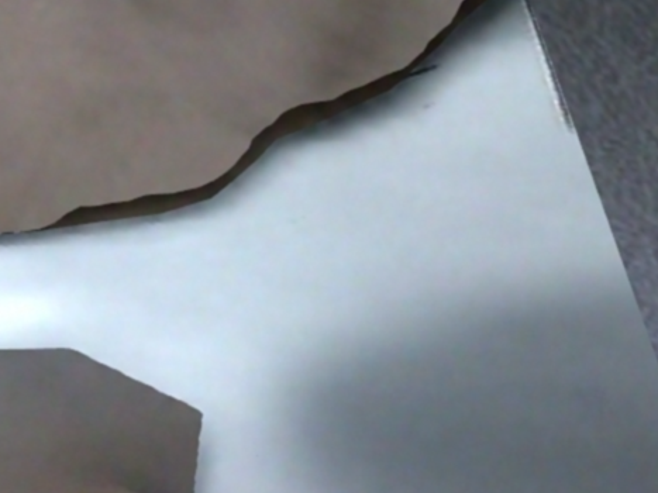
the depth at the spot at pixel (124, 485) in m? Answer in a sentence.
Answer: The depth of the spot at pixel (124, 485) is 1.84 m.
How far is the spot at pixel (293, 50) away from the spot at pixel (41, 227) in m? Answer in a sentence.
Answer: The direct distance between the spot at pixel (293, 50) and the spot at pixel (41, 227) works out to 0.12 m.
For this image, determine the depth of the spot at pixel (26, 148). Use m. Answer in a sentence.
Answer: The spot at pixel (26, 148) sits 1.99 m from the camera.
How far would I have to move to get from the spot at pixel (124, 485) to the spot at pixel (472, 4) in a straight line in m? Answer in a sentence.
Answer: The vector from the spot at pixel (124, 485) to the spot at pixel (472, 4) has a length of 0.33 m.
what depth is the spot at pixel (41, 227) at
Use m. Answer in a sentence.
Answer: From the viewpoint of this photo, the spot at pixel (41, 227) is 1.98 m away.
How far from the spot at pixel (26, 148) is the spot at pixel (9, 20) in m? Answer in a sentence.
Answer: The distance from the spot at pixel (9, 20) to the spot at pixel (26, 148) is 0.04 m.
